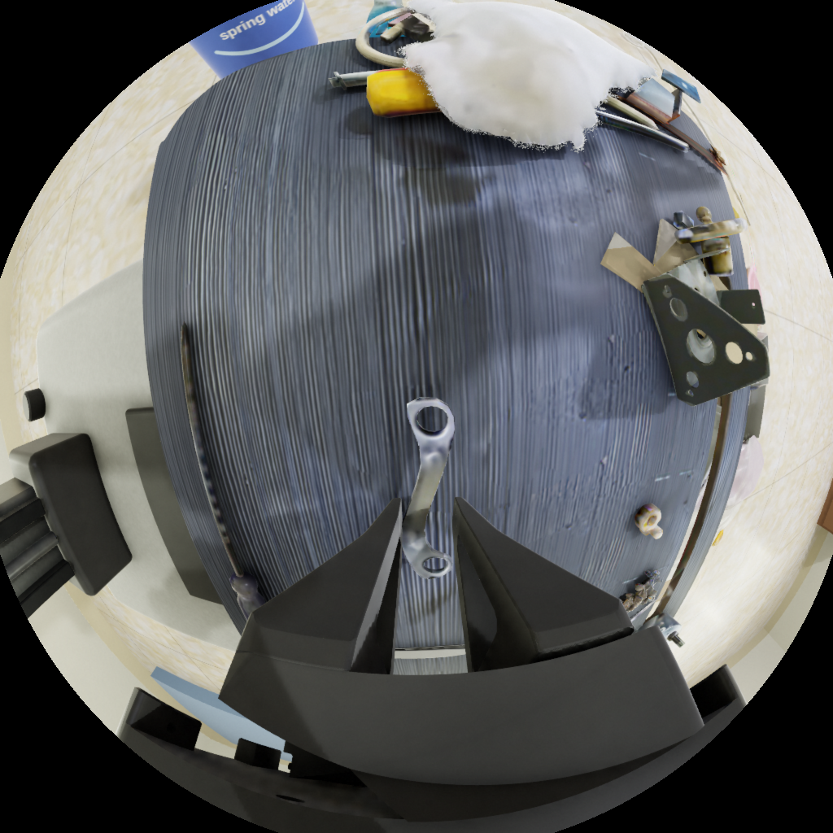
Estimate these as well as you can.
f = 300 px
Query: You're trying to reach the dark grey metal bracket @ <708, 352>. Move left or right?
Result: right
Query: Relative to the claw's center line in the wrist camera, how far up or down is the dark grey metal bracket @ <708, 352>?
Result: up 66 millimetres
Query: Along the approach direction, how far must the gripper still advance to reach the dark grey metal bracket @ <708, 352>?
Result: about 25 millimetres
